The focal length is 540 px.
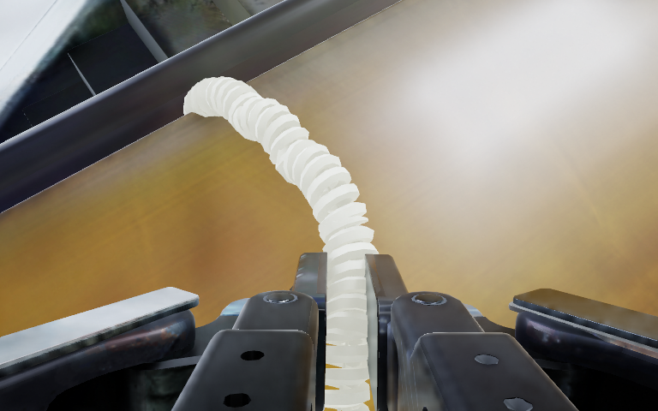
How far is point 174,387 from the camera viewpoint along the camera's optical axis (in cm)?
7.6

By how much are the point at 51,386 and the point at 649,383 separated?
0.073m

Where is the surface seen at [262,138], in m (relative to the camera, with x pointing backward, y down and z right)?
(-0.156, -0.019, -0.019)

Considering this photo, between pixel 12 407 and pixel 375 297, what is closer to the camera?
pixel 12 407

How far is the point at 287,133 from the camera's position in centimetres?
14.9

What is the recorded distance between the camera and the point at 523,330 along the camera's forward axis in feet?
0.258

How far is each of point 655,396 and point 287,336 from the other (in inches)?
1.94

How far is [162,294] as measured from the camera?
85mm

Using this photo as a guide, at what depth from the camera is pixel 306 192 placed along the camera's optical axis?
0.463 ft

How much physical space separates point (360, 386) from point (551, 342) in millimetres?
54

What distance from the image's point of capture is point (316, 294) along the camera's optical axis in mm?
97

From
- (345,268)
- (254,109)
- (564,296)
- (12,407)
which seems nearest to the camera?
(12,407)

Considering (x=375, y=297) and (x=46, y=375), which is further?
(x=375, y=297)

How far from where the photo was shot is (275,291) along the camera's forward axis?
9.0cm

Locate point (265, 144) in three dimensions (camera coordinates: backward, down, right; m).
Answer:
(-0.154, -0.017, -0.018)

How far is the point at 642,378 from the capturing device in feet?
0.222

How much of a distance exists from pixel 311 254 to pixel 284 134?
0.040 metres
